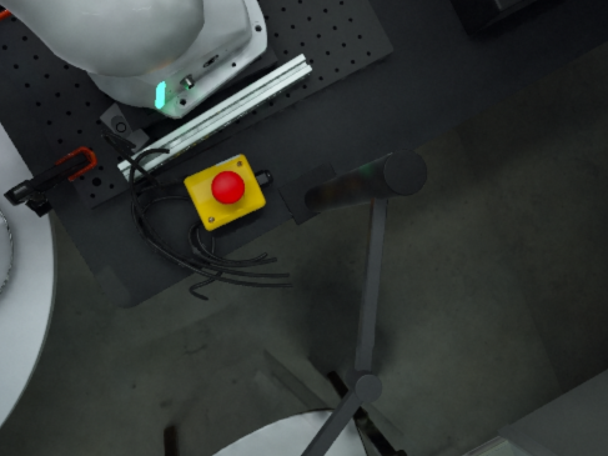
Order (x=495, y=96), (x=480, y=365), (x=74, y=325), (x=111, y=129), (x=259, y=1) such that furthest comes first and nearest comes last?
(x=480, y=365) → (x=74, y=325) → (x=495, y=96) → (x=259, y=1) → (x=111, y=129)

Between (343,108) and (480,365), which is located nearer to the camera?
(343,108)

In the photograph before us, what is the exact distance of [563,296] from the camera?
1.845 meters

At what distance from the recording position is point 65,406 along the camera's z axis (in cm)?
153.8

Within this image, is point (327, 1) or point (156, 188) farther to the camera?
point (327, 1)

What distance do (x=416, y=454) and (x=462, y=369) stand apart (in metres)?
0.314

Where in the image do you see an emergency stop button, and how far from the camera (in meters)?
(224, 183), 0.604 meters

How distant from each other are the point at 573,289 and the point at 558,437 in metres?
0.505

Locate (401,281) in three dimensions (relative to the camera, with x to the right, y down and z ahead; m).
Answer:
(0.315, 0.174, 1.731)

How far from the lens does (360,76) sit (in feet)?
2.425

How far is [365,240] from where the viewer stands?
1707 mm

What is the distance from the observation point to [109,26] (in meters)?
0.290

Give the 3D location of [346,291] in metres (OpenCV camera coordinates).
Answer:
(0.135, 0.202, 1.696)

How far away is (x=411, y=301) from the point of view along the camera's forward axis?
1738mm

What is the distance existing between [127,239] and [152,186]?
0.078 meters

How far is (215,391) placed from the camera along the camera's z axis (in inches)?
63.74

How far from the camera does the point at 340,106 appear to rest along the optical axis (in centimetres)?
73.4

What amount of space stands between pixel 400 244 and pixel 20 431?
1.246m
